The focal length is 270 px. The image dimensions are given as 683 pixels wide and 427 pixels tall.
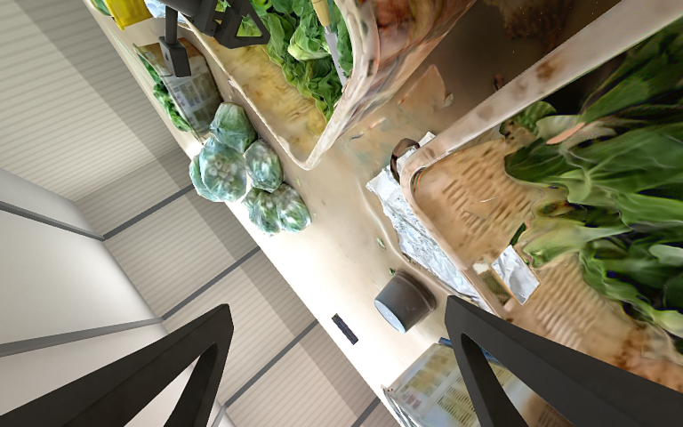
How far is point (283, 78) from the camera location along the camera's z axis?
0.732 m

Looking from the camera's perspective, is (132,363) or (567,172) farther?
(567,172)

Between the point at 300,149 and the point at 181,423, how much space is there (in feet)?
2.191

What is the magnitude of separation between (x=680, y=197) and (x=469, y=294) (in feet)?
2.768

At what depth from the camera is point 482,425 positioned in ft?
0.288

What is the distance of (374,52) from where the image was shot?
12.34 inches

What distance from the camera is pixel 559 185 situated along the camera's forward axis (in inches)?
17.02

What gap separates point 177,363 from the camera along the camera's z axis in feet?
0.248

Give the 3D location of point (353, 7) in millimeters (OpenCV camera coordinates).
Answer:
(13, -215, 282)

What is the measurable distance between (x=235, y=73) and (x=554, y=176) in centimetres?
72.9

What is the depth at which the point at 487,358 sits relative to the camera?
1.020 metres

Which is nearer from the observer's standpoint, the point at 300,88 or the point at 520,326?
the point at 520,326

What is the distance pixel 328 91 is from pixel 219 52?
31.7cm

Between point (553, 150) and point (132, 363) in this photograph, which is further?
point (553, 150)

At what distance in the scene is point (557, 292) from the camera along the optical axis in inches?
16.65

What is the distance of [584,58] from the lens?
160mm

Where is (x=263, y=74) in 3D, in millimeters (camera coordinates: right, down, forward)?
(-207, -370, 718)
